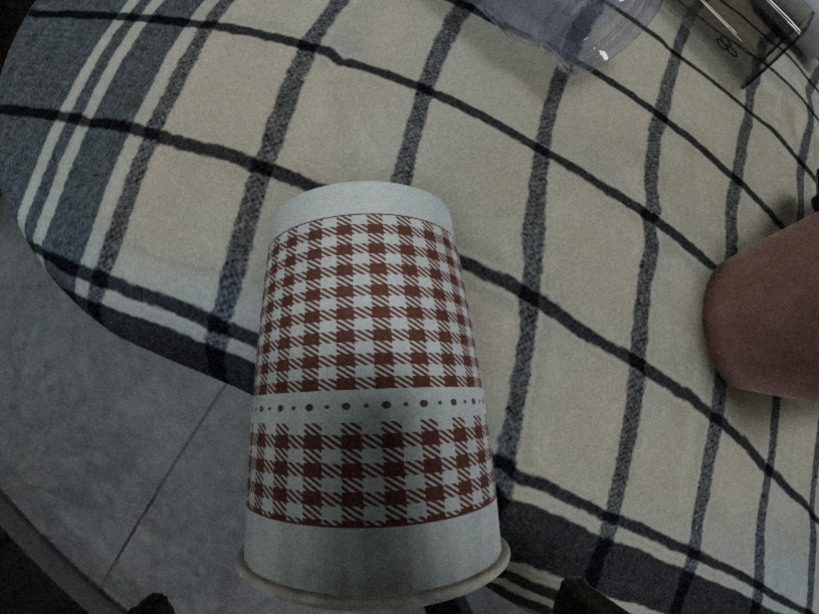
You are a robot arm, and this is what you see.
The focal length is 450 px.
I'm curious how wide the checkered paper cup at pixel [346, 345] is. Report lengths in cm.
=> About 5.4 cm.
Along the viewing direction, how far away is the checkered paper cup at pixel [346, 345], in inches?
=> About 3.6 in from the camera.
